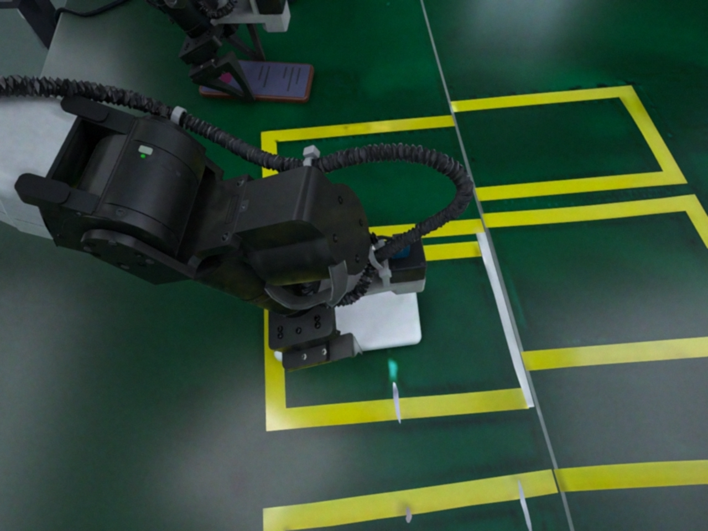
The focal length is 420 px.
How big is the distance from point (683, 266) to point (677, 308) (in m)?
0.057

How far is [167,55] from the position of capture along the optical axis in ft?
2.099

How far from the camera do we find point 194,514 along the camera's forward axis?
37.4 centimetres

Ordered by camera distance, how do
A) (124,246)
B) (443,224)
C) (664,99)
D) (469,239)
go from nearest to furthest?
(124,246), (443,224), (469,239), (664,99)

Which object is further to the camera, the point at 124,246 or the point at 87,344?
the point at 87,344

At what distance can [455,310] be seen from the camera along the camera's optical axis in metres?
0.456

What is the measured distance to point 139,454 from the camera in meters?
0.396

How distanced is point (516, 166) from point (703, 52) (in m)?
0.387

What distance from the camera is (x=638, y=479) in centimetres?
38.3

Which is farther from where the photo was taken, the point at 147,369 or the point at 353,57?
the point at 353,57

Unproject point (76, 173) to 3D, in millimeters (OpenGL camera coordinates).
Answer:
(-154, 51, -231)

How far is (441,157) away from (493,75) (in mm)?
477

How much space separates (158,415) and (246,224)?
280 mm

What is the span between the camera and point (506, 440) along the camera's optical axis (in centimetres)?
39.9

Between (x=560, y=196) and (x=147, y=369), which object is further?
(x=560, y=196)

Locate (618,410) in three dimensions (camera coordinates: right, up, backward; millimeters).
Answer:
(259, -143, -410)

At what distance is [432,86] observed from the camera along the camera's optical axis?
607 millimetres

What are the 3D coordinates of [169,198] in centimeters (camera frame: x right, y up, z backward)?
(-10.0, 3.6, -22.6)

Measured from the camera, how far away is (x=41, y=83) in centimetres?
20.6

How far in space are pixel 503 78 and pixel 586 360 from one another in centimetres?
41.6

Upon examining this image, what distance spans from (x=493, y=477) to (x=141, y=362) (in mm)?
366

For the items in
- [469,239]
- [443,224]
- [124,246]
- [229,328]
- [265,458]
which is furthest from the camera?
[469,239]

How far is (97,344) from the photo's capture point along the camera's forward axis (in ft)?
1.452
